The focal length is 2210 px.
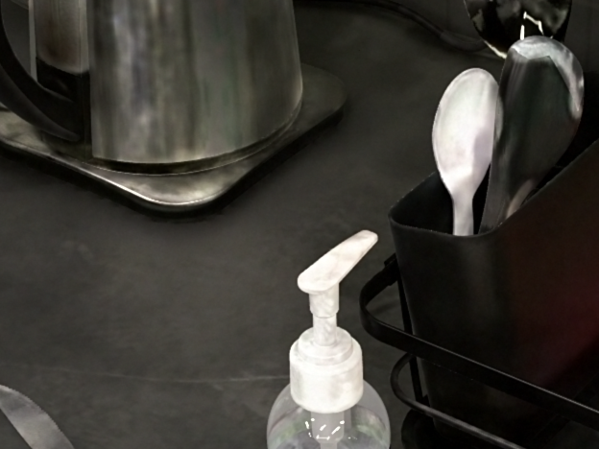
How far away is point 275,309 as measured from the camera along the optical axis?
1137mm

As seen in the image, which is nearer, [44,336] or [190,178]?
[44,336]

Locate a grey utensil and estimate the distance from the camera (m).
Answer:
(523,129), 0.944 m

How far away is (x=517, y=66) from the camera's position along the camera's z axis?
0.940 metres

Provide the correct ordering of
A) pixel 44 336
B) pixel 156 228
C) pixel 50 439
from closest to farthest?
pixel 50 439
pixel 44 336
pixel 156 228

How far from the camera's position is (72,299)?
3.773ft

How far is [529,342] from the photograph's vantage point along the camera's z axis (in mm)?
943

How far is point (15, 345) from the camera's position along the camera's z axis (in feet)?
3.672

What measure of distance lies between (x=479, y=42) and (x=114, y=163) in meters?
0.248

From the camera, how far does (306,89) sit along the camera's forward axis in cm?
128.6

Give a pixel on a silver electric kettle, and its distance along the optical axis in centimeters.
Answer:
(143, 81), 118.4 centimeters

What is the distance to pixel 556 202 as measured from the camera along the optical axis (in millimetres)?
941

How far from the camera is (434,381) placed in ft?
3.148

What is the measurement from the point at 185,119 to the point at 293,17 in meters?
0.094

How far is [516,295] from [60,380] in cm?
27.2

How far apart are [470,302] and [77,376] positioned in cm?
25.6

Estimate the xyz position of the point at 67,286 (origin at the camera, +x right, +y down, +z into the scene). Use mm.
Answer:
(-122, 33, 1160)

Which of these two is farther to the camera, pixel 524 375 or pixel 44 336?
pixel 44 336

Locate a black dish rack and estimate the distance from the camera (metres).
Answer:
[491,373], 0.889 metres

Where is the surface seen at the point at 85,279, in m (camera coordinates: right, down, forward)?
(-0.113, 0.029, 1.165)
